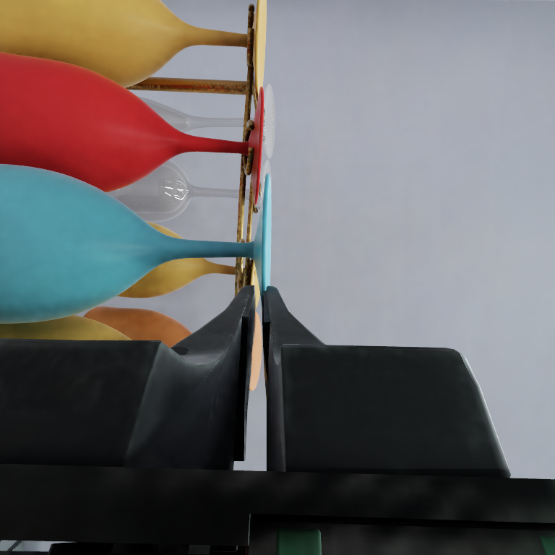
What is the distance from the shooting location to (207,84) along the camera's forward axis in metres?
0.275

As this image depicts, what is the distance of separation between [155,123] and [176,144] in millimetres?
17

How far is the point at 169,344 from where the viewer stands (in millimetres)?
310

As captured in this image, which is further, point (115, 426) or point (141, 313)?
point (141, 313)

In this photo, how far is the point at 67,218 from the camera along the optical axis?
142 millimetres

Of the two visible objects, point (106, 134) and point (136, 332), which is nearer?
point (106, 134)

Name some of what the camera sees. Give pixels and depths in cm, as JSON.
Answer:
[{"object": "blue wine glass", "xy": [41, 236], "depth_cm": 13.7}]

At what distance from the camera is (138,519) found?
0.025 meters

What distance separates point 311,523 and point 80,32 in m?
0.271

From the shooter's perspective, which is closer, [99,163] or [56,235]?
[56,235]

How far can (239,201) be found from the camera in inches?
9.24

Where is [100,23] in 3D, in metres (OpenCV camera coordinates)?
(-0.108, -0.155, 0.199)

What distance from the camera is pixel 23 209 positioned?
13.6 centimetres

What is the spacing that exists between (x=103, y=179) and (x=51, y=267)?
88mm

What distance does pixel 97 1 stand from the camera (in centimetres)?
19.5

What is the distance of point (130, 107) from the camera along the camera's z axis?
0.643ft

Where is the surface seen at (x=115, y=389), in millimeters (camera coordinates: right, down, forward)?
(-16, 11, 32)
